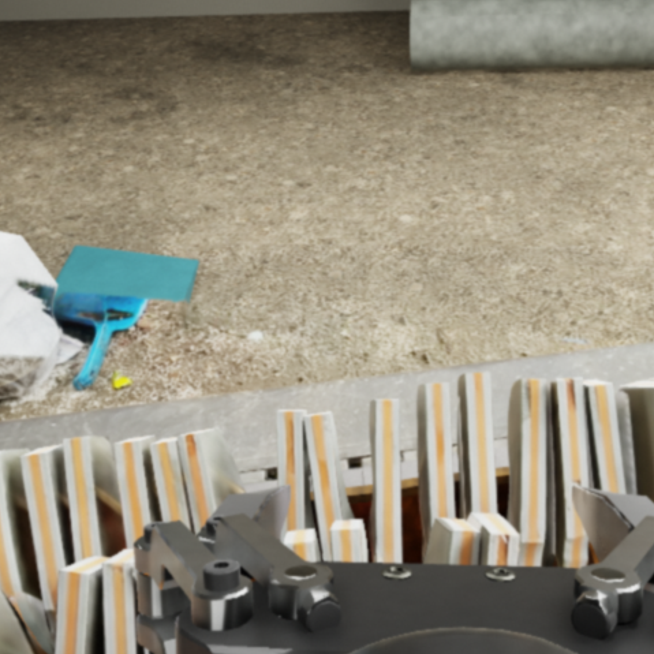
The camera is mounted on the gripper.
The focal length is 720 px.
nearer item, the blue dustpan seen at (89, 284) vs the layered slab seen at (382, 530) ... The layered slab.
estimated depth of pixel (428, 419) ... 0.33m.
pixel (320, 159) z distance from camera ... 1.94m.
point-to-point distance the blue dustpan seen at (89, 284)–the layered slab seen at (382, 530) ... 1.27m.
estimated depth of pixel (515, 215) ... 1.62m.
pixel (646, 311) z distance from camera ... 1.29m.
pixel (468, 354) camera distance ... 1.24m.
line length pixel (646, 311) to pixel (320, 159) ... 0.98m.
